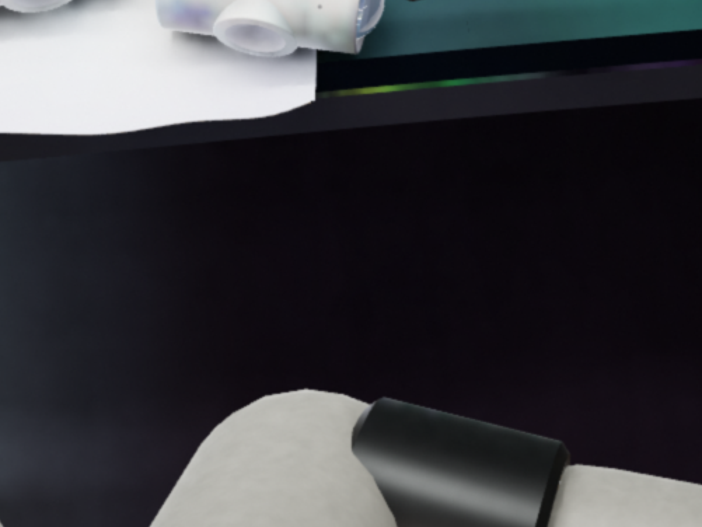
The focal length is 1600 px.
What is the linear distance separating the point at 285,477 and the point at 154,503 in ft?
3.36

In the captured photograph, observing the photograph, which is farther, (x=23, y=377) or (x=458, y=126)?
(x=458, y=126)

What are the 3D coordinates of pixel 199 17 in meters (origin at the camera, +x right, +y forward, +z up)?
(-0.071, 0.743, 0.115)

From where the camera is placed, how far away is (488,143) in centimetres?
161.3

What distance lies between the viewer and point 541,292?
60.39 inches

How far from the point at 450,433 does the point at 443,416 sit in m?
0.01

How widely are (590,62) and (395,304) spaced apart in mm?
760

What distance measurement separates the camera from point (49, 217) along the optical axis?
1.58 m

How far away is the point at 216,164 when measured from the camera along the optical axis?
63.32 inches

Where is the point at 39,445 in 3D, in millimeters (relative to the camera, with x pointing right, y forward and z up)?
(-288, 1470, -168)

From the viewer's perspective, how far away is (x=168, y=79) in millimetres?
763

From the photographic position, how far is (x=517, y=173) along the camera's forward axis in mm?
1596

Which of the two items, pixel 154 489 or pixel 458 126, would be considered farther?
pixel 458 126

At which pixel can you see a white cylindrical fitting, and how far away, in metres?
(271, 10), 0.731 metres

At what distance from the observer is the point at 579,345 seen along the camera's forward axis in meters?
1.51

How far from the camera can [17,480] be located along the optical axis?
4.771 feet

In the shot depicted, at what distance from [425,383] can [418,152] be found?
25.3cm

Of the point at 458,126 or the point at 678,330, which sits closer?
the point at 678,330
